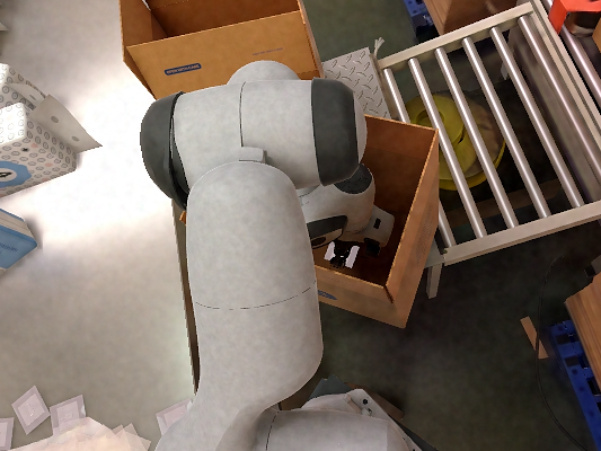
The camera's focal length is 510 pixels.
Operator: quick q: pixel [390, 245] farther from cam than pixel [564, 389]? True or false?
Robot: false
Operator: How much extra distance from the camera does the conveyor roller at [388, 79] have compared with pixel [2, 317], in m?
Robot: approx. 0.35 m
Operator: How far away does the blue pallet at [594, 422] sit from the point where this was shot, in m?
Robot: approx. 1.29 m
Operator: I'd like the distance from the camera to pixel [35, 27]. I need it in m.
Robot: approx. 1.25 m
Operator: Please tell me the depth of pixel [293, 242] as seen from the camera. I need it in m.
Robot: approx. 0.41 m
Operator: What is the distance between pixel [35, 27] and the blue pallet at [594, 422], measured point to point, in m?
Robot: approx. 1.72 m
